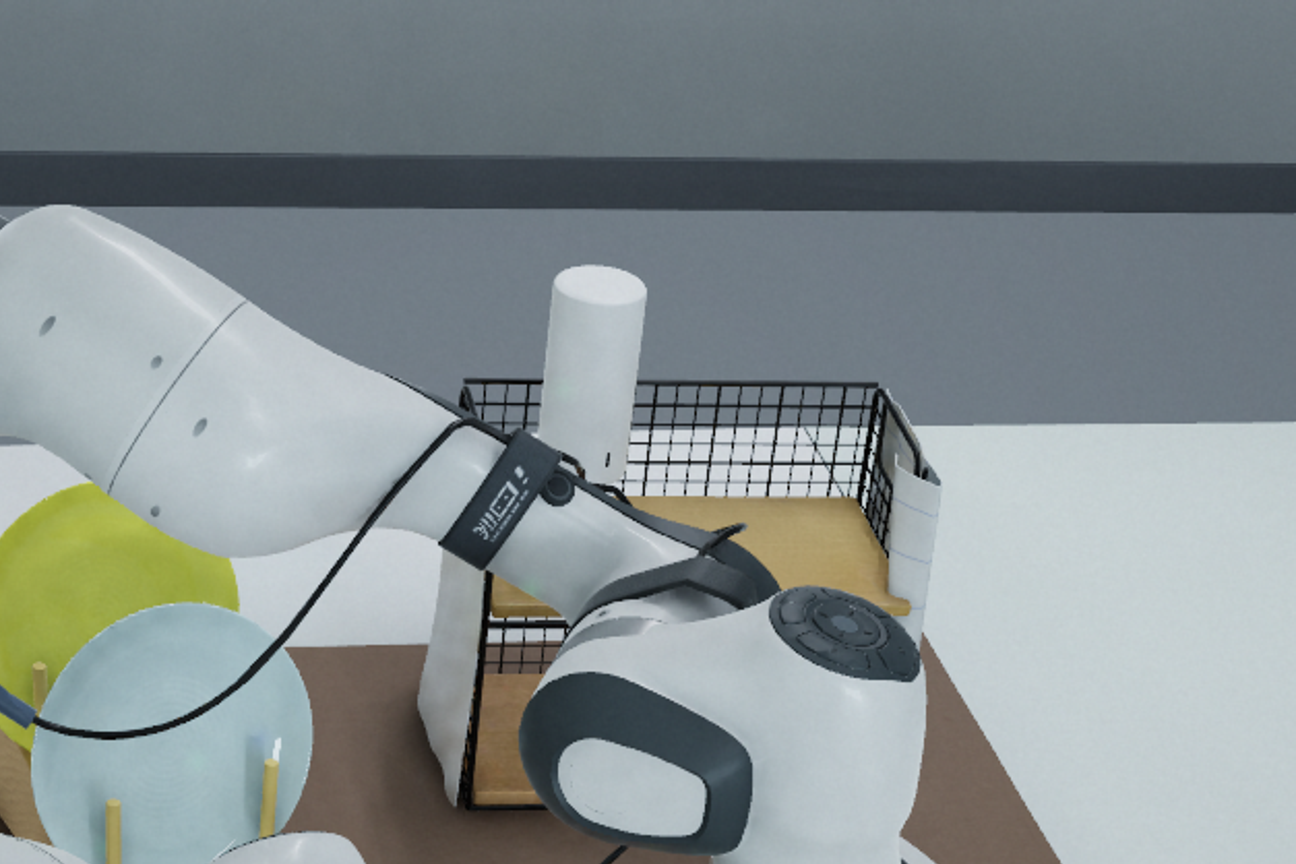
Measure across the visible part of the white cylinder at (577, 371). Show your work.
Real span ≈ 5.8 cm
Endpoints: (546, 368), (636, 379)
Apparent span = √((636 - 546)² + (379 - 368)²) = 91 px
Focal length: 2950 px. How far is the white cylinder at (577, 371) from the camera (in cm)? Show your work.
Depth = focal length × real span / apparent span = 2950 × 5.8 / 91 = 188.0 cm
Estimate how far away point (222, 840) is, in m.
1.836
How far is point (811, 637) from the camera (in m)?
1.287
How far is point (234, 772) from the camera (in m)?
1.832
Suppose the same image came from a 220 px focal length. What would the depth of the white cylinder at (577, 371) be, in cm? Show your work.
Depth = focal length × real span / apparent span = 220 × 5.8 / 91 = 14.0 cm
